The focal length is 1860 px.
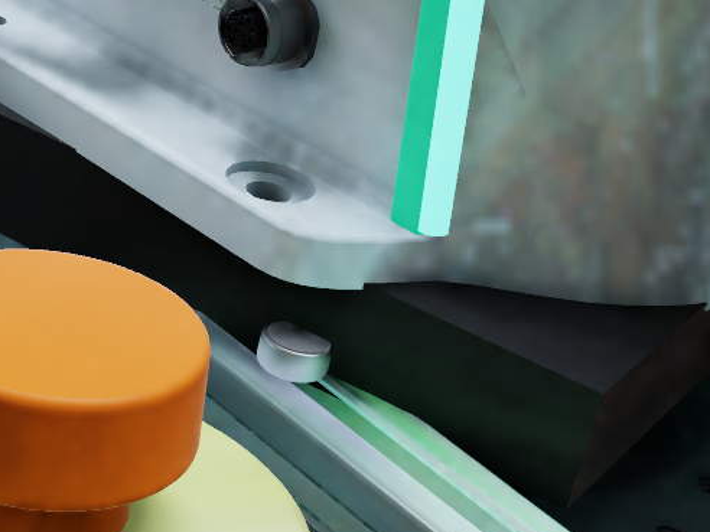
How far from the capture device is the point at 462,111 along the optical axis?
0.331 m

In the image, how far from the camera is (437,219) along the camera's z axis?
0.338 metres

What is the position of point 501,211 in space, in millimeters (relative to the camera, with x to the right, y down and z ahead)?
(27, -10, 343)

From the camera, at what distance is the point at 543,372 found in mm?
324

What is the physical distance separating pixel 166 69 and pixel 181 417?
161 millimetres

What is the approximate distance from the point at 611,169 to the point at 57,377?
0.153 meters

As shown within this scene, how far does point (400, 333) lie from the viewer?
1.107ft

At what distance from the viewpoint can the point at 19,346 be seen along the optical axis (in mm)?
224

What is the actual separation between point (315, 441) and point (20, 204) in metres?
0.086

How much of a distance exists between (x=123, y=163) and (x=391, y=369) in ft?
0.212

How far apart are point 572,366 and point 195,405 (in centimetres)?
11.1

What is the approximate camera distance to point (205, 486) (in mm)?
259

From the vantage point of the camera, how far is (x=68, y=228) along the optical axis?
37.0cm

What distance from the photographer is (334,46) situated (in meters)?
0.349

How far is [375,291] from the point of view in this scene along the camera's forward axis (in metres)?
0.338

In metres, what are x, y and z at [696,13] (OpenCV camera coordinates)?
(0.062, -0.046, 0.339)

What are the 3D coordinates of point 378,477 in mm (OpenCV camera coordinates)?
(4, 37, 320)
